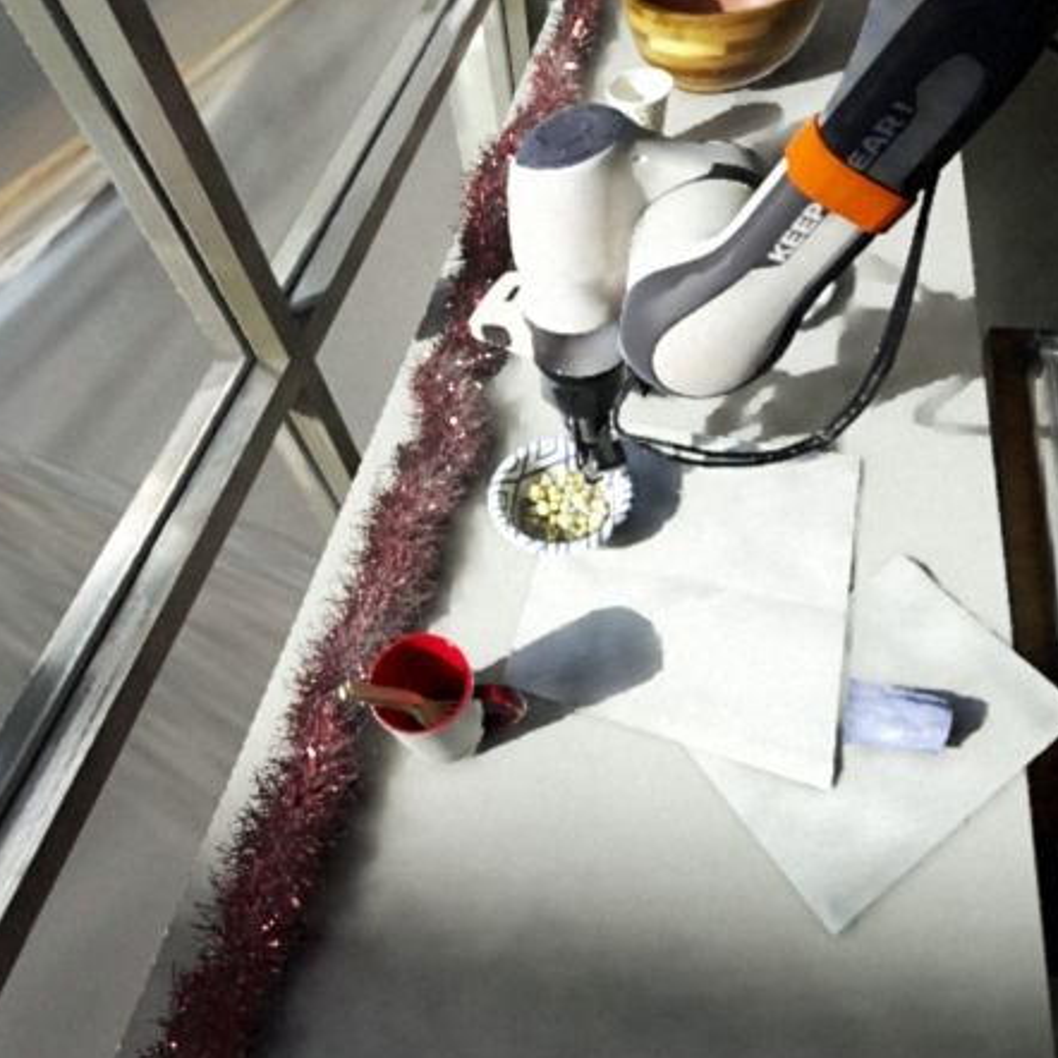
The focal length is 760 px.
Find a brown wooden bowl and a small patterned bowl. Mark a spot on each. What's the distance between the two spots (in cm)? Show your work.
Brown wooden bowl: pixel (716, 41), depth ≈ 107.1 cm
Small patterned bowl: pixel (508, 506), depth ≈ 80.6 cm
Offset across the image ≈ 72.5 cm
Depth offset = 107.1 − 80.6 = 26.5 cm
Distance = √(offset across the image² + depth offset²) = √(72.5² + 26.5²) = 77.2 cm
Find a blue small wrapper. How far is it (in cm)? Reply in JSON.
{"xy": [884, 716], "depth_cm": 62.6}
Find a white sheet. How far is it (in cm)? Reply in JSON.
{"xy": [865, 819], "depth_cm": 59.8}
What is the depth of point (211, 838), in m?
0.689
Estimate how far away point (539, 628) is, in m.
0.742
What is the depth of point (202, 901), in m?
0.661
